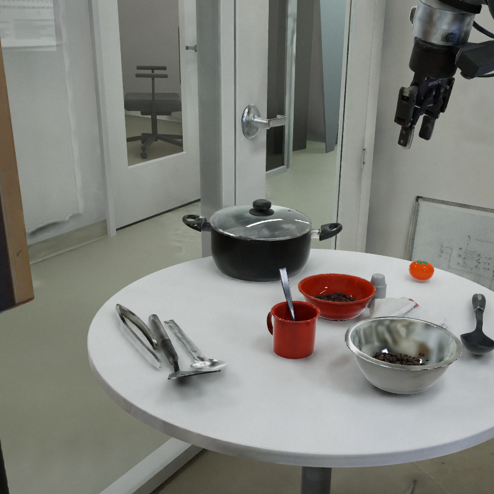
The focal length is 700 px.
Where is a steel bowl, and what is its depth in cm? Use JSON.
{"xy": [403, 340], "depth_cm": 129.5}
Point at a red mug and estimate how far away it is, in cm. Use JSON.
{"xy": [289, 340], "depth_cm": 127.4}
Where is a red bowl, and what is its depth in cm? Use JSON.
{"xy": [363, 286], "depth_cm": 151.1}
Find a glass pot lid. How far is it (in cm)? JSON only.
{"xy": [296, 222], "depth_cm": 165.0}
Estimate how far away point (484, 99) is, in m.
2.615
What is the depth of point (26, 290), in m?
0.984
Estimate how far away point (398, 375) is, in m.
1.142
